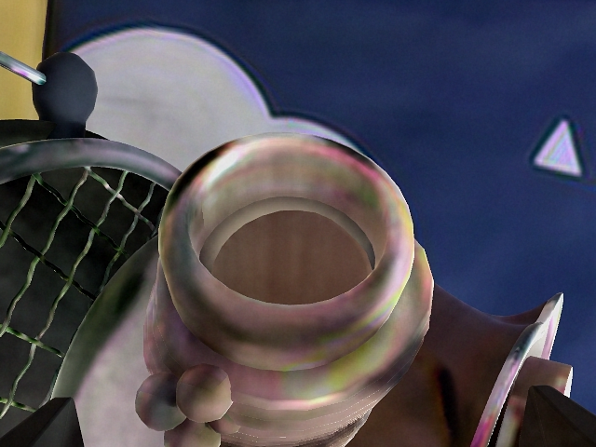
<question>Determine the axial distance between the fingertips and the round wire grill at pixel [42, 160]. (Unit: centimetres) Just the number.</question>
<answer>5.5</answer>
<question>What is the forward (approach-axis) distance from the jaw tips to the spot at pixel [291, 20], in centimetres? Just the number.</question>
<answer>28.1</answer>
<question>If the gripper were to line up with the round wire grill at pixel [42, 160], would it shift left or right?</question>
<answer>left</answer>
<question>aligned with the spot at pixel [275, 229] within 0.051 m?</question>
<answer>Yes.</answer>
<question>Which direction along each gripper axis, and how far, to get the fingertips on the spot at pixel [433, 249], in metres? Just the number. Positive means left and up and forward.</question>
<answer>-0.071, -0.096, 0.214</answer>
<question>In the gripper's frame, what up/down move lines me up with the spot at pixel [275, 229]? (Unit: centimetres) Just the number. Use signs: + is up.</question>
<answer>2.2</answer>
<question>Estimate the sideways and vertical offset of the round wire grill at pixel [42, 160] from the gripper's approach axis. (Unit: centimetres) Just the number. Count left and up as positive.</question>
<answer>5.3, 2.1</answer>
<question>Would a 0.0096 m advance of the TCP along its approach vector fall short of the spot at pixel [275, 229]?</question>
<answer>Yes.</answer>
